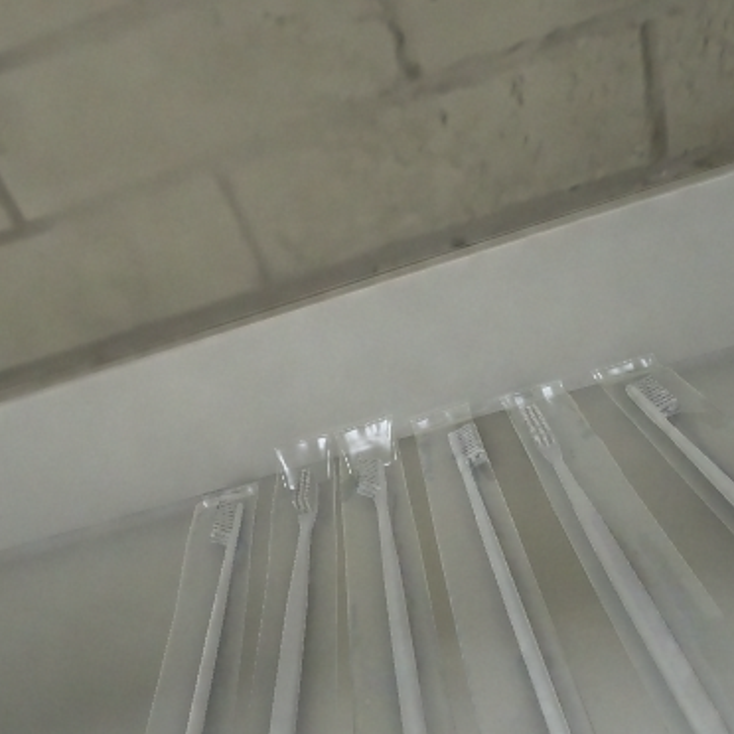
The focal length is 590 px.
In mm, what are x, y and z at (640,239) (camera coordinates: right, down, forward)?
(136, -64, 299)

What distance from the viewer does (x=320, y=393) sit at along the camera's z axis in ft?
1.092

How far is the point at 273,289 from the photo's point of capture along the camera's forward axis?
319 mm

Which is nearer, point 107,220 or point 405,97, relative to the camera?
point 405,97

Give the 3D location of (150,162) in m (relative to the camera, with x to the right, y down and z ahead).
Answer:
(-0.107, -0.101, 0.284)

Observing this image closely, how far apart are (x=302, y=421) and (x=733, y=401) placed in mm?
221

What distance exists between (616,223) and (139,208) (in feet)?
0.785

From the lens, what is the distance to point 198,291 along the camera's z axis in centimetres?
31.8

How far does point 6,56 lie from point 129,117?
2.24 inches

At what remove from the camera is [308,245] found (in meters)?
0.309

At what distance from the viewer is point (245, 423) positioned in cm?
34.0

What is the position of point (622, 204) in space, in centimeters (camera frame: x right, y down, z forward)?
(12.5, -8.1, 29.3)

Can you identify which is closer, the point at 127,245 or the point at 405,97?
the point at 405,97

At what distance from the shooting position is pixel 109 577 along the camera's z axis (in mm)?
324

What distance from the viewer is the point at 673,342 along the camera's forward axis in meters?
0.328

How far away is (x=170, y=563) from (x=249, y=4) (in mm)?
278

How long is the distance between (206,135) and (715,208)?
0.823ft

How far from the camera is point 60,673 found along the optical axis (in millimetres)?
276

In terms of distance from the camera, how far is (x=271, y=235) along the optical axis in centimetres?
30.5

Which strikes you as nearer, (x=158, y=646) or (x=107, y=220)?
(x=158, y=646)

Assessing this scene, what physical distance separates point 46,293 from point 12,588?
0.568 ft
